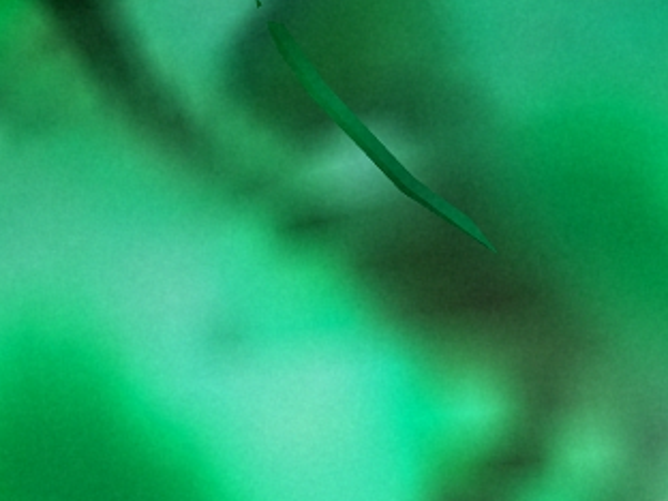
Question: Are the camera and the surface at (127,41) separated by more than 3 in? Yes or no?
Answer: Yes.

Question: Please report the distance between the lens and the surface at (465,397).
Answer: 7.7 in.

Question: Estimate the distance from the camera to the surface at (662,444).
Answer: 7.7 in.

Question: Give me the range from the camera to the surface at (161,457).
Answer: 7.5 in.

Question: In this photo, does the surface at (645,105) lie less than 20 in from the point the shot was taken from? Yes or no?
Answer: Yes.

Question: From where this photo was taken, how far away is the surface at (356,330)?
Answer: 7.7 in.

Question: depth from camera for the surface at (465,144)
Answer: 7.8 in.

